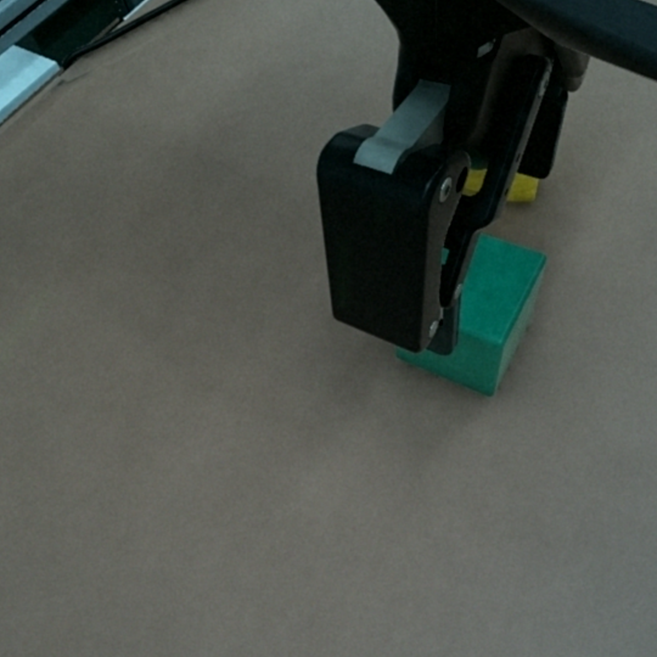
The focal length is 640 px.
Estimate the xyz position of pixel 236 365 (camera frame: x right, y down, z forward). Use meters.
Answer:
(-0.047, 0.019, 0.323)

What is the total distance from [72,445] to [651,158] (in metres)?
0.34

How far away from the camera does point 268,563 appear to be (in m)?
0.27

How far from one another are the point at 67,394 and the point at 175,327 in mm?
66

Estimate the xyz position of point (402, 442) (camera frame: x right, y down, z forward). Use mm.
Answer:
(33, 52, 291)

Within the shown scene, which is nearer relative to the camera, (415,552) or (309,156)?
(415,552)

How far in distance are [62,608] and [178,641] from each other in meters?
0.06

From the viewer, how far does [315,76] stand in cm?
43.2

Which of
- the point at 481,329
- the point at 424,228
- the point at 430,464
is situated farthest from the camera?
the point at 430,464

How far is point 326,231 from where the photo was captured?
0.494 ft

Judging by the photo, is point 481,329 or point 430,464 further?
point 430,464

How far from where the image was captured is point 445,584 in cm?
25.8

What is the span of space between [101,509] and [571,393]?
22.2 centimetres

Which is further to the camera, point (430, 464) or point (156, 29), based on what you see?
point (156, 29)

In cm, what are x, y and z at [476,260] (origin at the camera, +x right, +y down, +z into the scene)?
(6.3, -2.9, 27.6)

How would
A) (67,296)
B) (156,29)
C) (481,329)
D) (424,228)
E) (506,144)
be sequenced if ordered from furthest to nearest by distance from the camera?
1. (156,29)
2. (67,296)
3. (481,329)
4. (506,144)
5. (424,228)

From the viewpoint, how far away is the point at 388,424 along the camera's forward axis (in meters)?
0.30

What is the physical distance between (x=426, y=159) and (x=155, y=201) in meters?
0.29

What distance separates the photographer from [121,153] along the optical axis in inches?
16.47

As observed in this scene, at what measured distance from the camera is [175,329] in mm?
339

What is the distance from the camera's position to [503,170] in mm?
165

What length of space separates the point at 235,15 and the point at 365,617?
428 mm

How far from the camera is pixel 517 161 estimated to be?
0.554ft
